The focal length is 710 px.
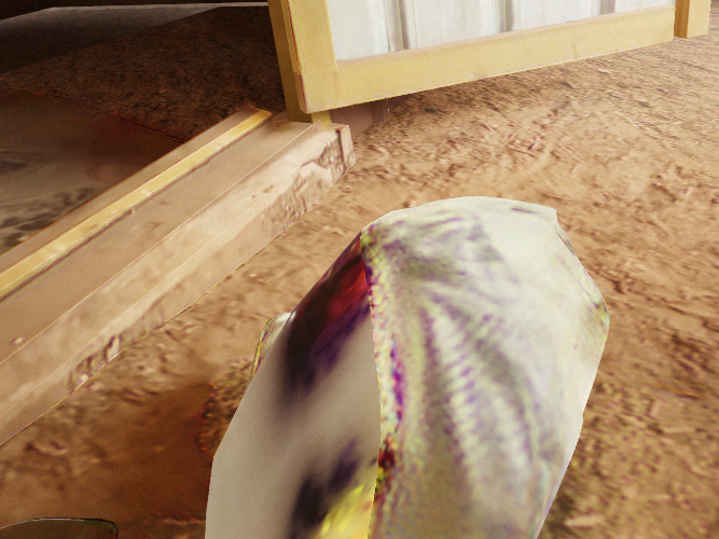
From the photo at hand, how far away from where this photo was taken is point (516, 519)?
21.0 centimetres

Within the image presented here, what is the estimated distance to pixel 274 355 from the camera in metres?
0.34

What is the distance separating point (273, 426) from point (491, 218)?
0.14 metres

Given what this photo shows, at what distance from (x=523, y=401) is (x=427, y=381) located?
0.03m

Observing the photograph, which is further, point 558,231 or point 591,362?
point 558,231

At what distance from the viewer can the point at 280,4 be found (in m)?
1.07

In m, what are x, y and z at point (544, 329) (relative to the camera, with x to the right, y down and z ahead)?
(0.066, 0.021, 0.248)

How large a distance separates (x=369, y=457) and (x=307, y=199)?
86.8 centimetres

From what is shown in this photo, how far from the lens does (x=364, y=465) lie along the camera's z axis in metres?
0.24

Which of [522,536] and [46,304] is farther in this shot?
[46,304]

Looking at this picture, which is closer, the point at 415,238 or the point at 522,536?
the point at 522,536

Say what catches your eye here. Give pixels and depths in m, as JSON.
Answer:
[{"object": "off-white sack", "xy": [386, 418], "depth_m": 0.239}]

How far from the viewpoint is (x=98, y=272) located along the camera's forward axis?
803 millimetres

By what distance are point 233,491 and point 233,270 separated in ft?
1.97

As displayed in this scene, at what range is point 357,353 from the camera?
268 millimetres

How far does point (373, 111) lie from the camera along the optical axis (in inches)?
53.09

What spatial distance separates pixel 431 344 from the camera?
244mm

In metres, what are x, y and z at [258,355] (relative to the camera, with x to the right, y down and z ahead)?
(-0.088, 0.075, 0.618)
